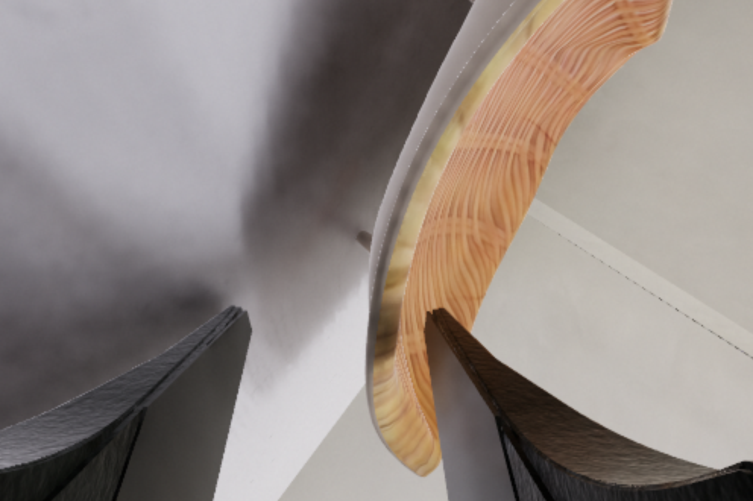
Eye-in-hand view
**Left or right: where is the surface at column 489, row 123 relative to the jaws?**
I'd say right.

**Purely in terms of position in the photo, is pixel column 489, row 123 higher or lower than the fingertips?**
Pixel column 489, row 123 is higher in the photo.

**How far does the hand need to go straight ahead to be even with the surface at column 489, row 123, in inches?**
Looks like 4.1 inches.

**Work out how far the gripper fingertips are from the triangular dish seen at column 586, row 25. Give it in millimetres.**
The triangular dish seen at column 586, row 25 is 165 millimetres away.

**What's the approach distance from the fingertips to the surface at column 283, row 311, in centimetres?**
Roughly 2.8 centimetres ahead of the tips.

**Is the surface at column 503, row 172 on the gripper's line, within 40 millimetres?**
No.

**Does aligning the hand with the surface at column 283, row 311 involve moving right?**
No.

